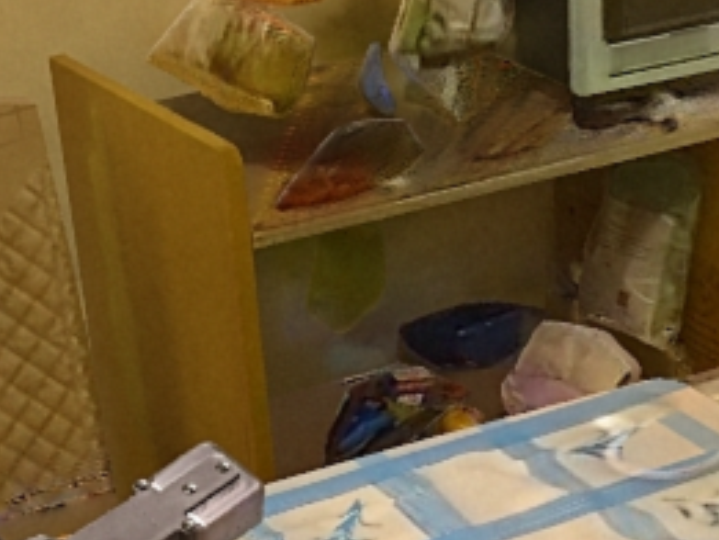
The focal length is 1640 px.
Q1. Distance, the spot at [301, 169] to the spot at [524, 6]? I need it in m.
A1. 0.35 m

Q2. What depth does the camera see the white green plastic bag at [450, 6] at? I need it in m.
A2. 1.87 m

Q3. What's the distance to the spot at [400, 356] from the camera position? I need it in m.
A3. 2.03 m

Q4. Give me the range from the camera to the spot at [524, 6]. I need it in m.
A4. 1.88 m

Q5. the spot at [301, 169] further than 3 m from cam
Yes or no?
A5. No

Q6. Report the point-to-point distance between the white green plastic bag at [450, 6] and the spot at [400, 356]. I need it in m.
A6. 0.43 m

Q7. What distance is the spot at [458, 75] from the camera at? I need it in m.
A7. 1.86 m

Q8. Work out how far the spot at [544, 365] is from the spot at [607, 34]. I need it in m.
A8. 0.37 m

